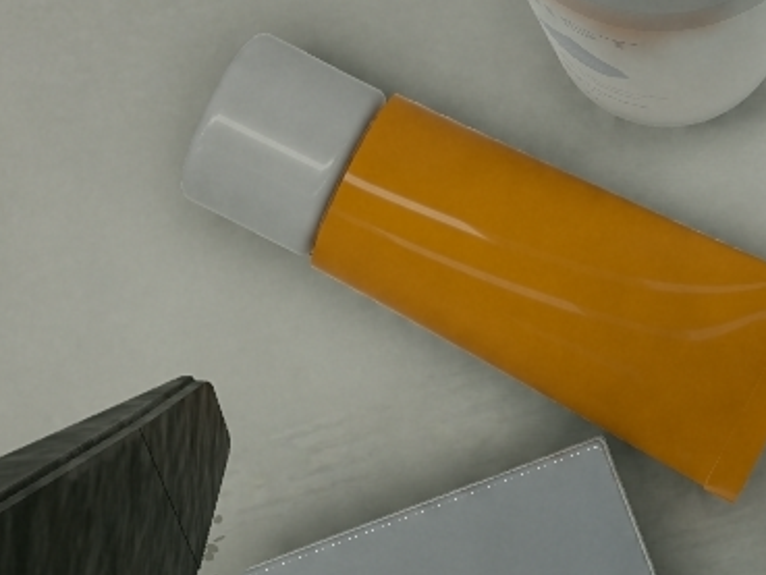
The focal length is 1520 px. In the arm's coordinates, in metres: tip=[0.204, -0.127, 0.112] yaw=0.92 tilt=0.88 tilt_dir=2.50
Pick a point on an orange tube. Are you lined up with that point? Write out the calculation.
Orange tube: at (486, 208)
Where the gripper would land if lowered vertically: (632, 335)
Gap right in the picture ≈ -0.026 m
Gap up in the picture ≈ 0.021 m
Picture right, in the arm's axes = (cos(yaw), sin(yaw)) = (cos(0.92), sin(0.92)) = (0.606, 0.796)
Picture up, in the arm's axes = (-sin(yaw), cos(yaw)) = (-0.796, 0.606)
Move = gap right × picture right + gap up × picture up = -0.026 × (0.606, 0.796) + 0.021 × (-0.796, 0.606) = (-0.032, -0.008) m
Target = tip + move = (0.204, -0.127) + (-0.032, -0.008) = (0.172, -0.135) m
Distance to move = √((-0.032)² + (-0.008)²) = 0.033 m
Lined up (within 0.02 m)? 0.033 ≥ 0.02, so no
